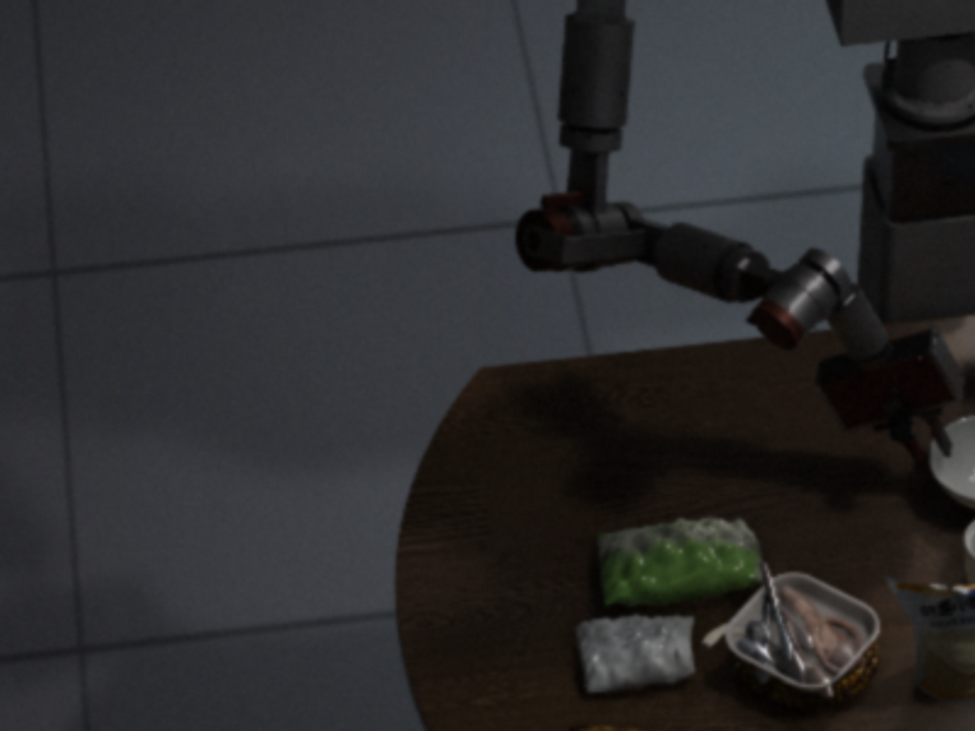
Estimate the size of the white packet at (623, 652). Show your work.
True span: about 12.6 cm
Edge pixels: (581, 657), (691, 646)
Span in pixels = sqrt((691 - 581)^2 + (657 - 646)^2) = 111 px
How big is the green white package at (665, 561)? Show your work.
True span: about 18.7 cm
Edge pixels: (601, 570), (759, 550)
Span in pixels = sqrt((759 - 601)^2 + (570 - 550)^2) = 159 px
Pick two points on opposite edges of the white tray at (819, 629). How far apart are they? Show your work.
True span: about 15.1 cm
Edge pixels: (748, 601), (855, 669)
Span in pixels = sqrt((855 - 748)^2 + (669 - 601)^2) = 127 px
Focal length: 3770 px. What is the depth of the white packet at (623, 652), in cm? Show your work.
Distance = focal length * true span / span in pixels = 3770 * 12.6 / 111 = 427.9 cm
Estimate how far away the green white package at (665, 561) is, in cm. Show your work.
Distance = focal length * true span / span in pixels = 3770 * 18.7 / 159 = 443.4 cm
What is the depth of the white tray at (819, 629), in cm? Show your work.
Distance = focal length * true span / span in pixels = 3770 * 15.1 / 127 = 448.2 cm
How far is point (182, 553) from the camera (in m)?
5.467
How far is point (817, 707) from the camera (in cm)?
428.8
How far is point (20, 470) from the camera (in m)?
5.588
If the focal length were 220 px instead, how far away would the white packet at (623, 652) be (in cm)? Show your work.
Distance = focal length * true span / span in pixels = 220 * 12.6 / 111 = 25.0 cm
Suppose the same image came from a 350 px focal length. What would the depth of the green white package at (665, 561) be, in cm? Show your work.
Distance = focal length * true span / span in pixels = 350 * 18.7 / 159 = 41.2 cm
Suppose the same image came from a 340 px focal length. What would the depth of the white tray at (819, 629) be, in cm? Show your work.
Distance = focal length * true span / span in pixels = 340 * 15.1 / 127 = 40.4 cm
